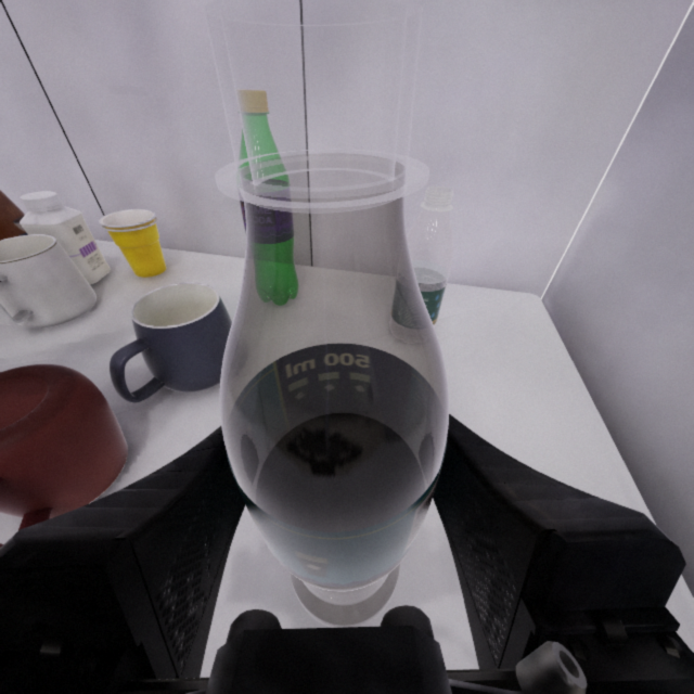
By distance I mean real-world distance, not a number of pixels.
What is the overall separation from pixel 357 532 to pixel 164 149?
614 mm

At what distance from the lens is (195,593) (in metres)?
0.070

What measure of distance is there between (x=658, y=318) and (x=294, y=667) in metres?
0.412

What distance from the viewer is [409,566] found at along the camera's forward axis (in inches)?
8.38

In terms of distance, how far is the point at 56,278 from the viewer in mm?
381

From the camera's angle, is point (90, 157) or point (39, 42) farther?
point (90, 157)

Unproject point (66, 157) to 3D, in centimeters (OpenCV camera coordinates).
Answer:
(-47.4, -32.0, 51.9)

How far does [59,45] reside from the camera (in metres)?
0.418

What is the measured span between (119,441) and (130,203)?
19.45 inches

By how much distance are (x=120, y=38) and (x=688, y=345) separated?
729 mm

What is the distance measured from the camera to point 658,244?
0.998 ft

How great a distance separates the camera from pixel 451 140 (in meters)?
0.398

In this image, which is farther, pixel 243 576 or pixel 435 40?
pixel 435 40

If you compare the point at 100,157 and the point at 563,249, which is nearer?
the point at 563,249

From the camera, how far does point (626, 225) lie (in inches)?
13.67

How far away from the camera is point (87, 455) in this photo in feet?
0.707

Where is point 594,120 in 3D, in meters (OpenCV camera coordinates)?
(0.290, -0.265, 0.359)
